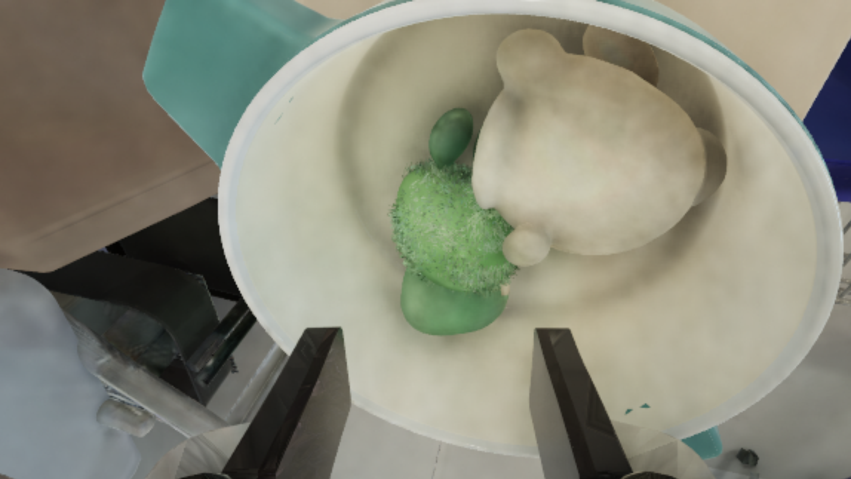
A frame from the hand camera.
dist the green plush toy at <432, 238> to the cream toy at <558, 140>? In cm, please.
4.5

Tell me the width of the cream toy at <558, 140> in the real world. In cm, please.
4.7

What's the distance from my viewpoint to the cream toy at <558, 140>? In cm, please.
9.8

